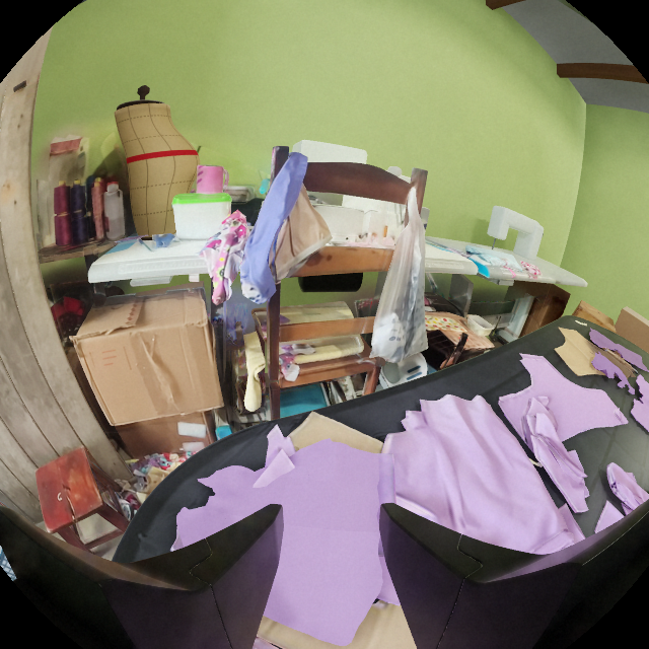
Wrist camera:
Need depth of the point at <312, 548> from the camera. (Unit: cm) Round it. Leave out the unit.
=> 14
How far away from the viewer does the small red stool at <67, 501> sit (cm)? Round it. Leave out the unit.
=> 39
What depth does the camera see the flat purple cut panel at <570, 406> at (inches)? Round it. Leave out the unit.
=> 12
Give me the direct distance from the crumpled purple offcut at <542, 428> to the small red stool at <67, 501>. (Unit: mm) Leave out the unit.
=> 983
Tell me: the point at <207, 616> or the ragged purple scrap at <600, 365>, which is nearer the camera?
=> point at <207, 616>
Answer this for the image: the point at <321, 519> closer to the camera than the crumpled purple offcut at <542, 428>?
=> yes
